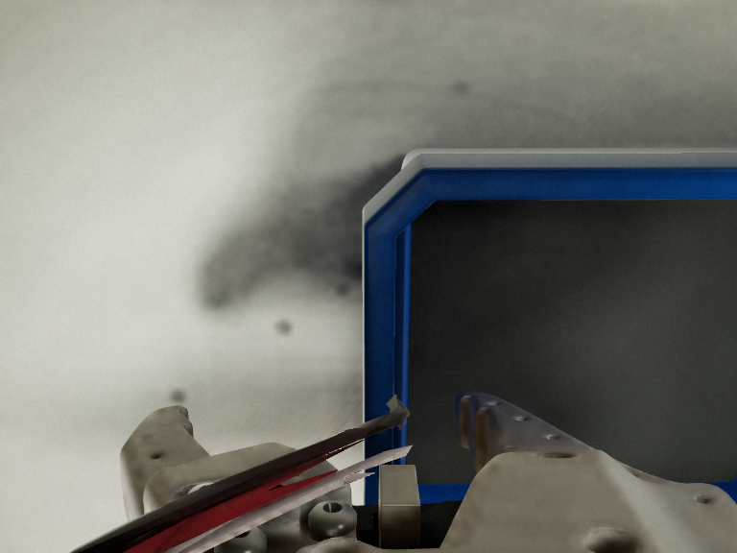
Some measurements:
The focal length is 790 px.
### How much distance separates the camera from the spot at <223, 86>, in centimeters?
17.8

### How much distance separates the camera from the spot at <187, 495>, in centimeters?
6.2

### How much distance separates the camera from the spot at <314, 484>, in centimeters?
7.0

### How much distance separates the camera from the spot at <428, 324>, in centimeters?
19.7

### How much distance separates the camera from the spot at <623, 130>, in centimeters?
18.2

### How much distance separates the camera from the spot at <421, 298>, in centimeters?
19.5

